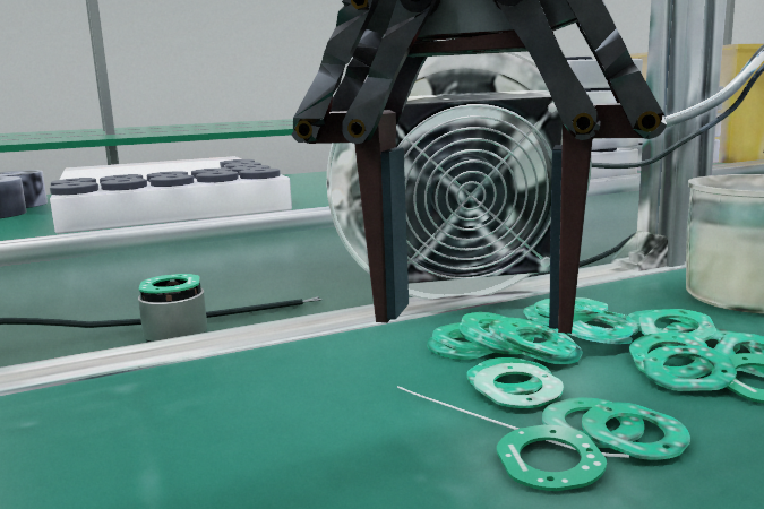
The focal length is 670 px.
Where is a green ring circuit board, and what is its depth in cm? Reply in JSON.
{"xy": [505, 448], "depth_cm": 27.9}
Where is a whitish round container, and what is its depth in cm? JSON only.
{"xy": [746, 225], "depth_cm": 43.1}
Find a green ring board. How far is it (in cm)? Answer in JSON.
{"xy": [728, 344], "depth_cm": 37.0}
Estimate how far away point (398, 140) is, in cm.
41.5
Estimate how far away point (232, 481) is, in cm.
26.9
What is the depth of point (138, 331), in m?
0.507
